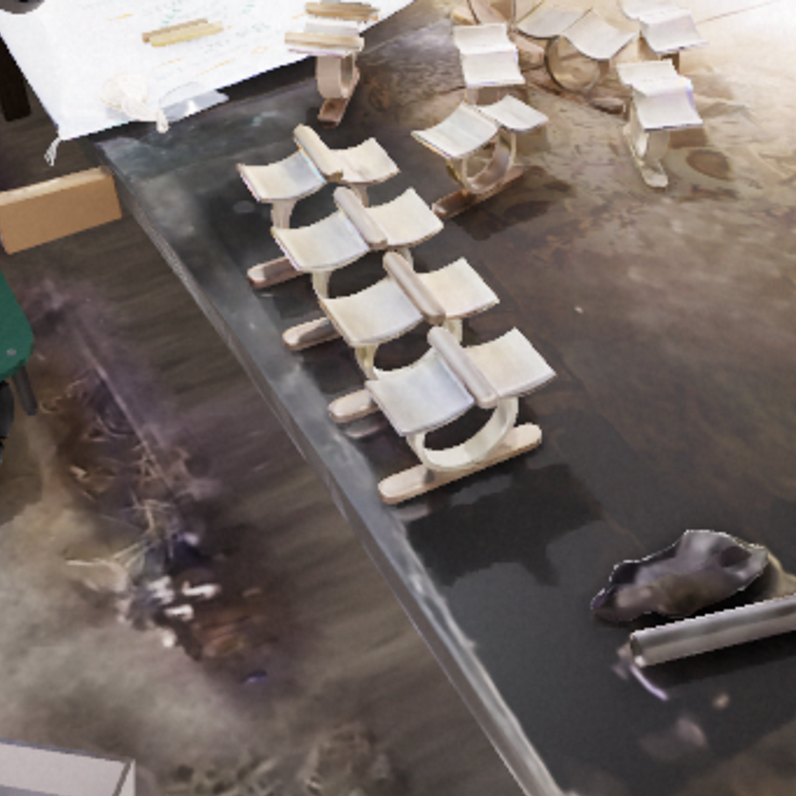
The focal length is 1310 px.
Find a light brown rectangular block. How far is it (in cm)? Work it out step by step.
Pixel: (33, 206)
Edges: (48, 179), (64, 235)
Apparent size = sqrt((64 - 48)^2 + (235 - 179)^2) = 58 px
True size: about 5.5 cm
Depth = focal length * true size / apparent size = 1310 * 5.5 / 58 = 124.2 cm
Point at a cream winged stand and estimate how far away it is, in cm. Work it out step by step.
Pixel: (486, 57)
Edges: (462, 68), (518, 57)
Apparent size = sqrt((518 - 462)^2 + (68 - 57)^2) = 57 px
True size: about 5.3 cm
Depth = focal length * true size / apparent size = 1310 * 5.3 / 57 = 121.8 cm
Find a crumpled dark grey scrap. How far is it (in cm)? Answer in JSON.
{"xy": [629, 589], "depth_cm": 84.2}
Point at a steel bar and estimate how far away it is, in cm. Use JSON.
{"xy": [703, 626], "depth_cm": 81.3}
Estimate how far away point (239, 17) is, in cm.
141.6
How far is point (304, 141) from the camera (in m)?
1.062
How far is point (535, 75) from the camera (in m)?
1.313
